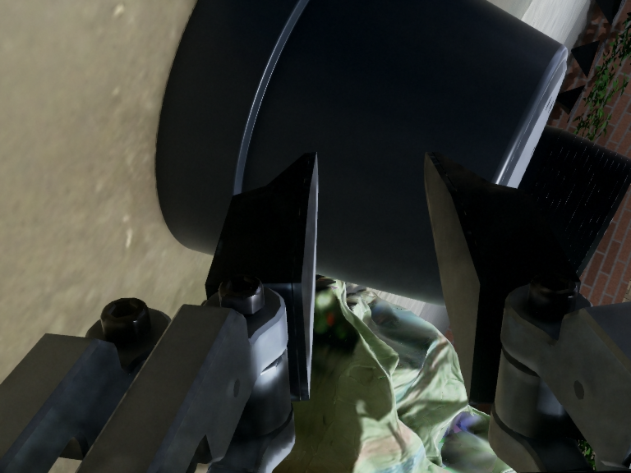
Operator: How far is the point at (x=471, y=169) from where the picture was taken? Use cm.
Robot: 29.8
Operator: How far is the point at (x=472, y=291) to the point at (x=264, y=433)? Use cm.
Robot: 3.3
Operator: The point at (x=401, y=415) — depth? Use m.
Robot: 0.805
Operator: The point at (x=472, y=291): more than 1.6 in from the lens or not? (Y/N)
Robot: Y.
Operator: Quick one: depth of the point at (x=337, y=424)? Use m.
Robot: 0.596
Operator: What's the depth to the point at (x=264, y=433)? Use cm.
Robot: 8.2
